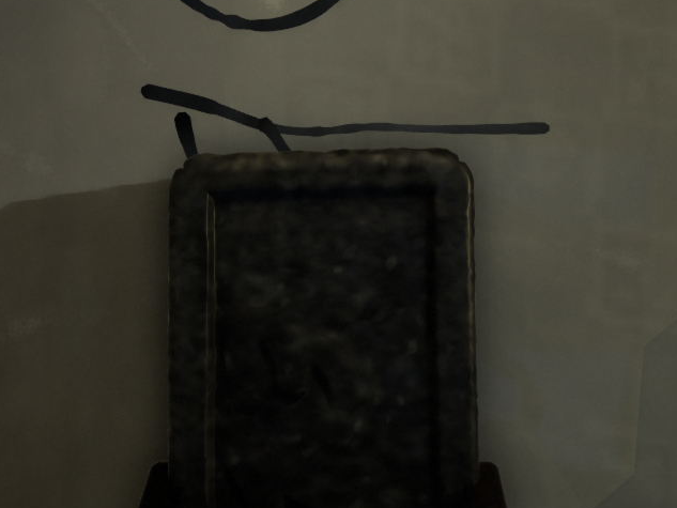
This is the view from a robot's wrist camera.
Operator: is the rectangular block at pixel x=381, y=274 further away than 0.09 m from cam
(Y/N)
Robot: Y
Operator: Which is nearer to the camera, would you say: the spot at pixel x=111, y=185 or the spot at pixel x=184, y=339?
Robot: The spot at pixel x=184, y=339 is in front.
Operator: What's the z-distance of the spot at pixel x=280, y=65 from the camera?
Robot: About 0.163 m from the camera.
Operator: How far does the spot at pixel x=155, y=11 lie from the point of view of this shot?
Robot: The spot at pixel x=155, y=11 sits about 0.163 m away.
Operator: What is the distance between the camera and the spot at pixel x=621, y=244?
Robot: 0.161 m.
